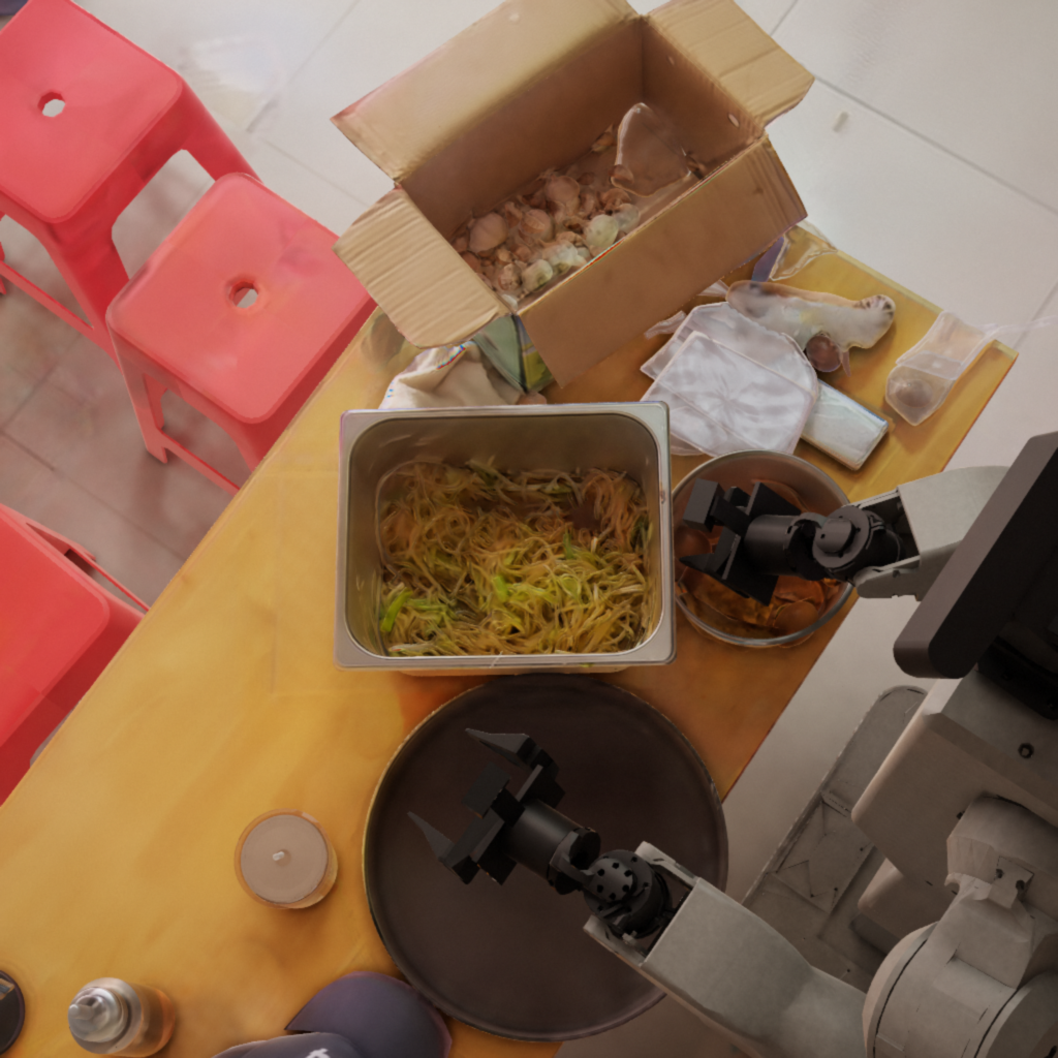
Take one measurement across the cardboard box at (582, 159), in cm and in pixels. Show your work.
Real size ≈ 49.3 cm
Opposite edges: (375, 301), (767, 34)
Size in the image = √((767 - 375)² + (301 - 34)²) = 474 px
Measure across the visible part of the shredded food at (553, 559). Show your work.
Real size ≈ 27.2 cm
Opposite edges: (383, 559), (647, 559)
Size in the image = 647 - 383 = 264 px
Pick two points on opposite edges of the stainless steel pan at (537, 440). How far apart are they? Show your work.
Real size ≈ 32.3 cm
Opposite edges: (335, 545), (673, 535)
Size in the image = √((673 - 335)² + (545 - 535)²) = 338 px
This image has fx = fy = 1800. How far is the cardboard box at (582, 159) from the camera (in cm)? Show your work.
Distance from the camera = focal length × real size / size in the image = 1800 × 49.3 / 474 = 187.2 cm
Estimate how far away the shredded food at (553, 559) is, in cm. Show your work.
Distance from the camera = focal length × real size / size in the image = 1800 × 27.2 / 264 = 185.5 cm
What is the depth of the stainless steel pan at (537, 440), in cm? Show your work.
Distance from the camera = focal length × real size / size in the image = 1800 × 32.3 / 338 = 172.0 cm
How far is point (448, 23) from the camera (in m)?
2.942
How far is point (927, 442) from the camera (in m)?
1.874
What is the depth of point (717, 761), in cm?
178.8
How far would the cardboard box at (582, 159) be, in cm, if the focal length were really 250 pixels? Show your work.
Distance from the camera = focal length × real size / size in the image = 250 × 49.3 / 474 = 26.0 cm
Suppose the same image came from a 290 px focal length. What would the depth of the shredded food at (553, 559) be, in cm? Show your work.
Distance from the camera = focal length × real size / size in the image = 290 × 27.2 / 264 = 29.9 cm
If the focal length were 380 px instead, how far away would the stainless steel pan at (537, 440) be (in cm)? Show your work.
Distance from the camera = focal length × real size / size in the image = 380 × 32.3 / 338 = 36.3 cm
